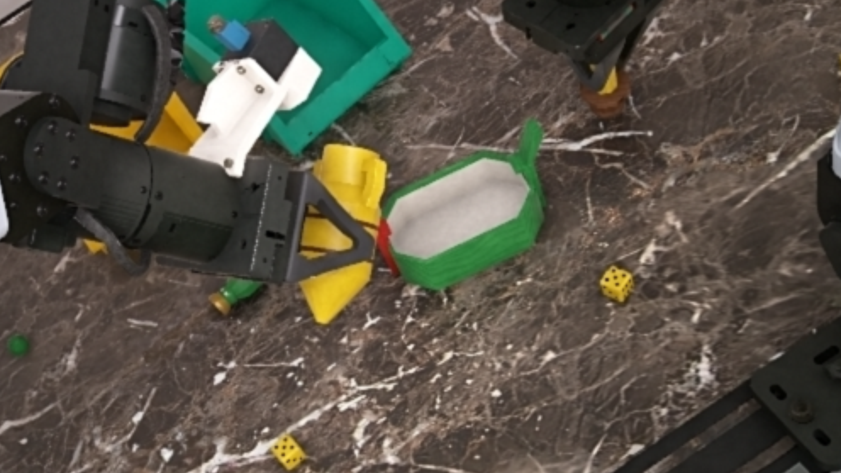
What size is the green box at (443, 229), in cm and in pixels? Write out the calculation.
Actual size ≈ 11.4 cm
Edges: (386, 261), (537, 179)
Apparent size = √((537 - 386)² + (261 - 179)²) = 172 px
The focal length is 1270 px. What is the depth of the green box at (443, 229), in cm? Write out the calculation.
Depth = focal length · actual size / apparent size = 1270 · 11.4 / 172 = 84.2 cm
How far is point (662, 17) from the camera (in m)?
0.920
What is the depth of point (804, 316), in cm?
75.9
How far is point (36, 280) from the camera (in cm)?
98.4
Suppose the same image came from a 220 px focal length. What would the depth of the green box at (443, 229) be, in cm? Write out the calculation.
Depth = focal length · actual size / apparent size = 220 · 11.4 / 172 = 14.6 cm
